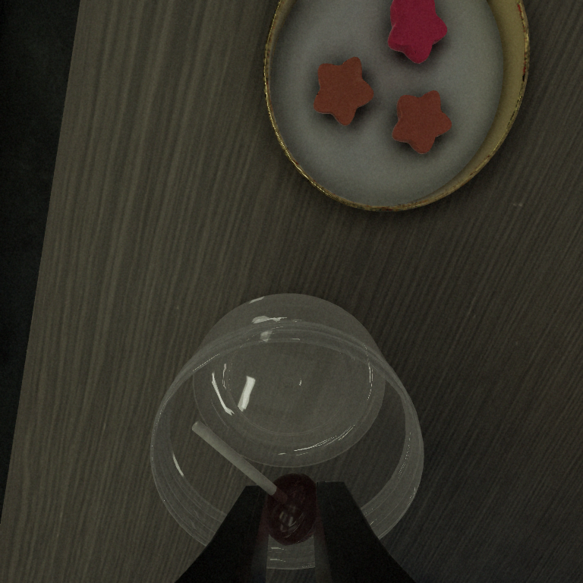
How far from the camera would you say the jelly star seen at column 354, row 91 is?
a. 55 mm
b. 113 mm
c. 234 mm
b
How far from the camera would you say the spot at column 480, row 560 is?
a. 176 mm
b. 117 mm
a
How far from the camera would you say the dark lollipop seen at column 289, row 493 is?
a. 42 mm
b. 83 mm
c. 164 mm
b
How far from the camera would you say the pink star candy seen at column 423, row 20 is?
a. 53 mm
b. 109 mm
b
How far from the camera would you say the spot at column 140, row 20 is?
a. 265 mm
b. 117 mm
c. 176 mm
b
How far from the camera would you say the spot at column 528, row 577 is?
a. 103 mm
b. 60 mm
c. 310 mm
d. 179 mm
d
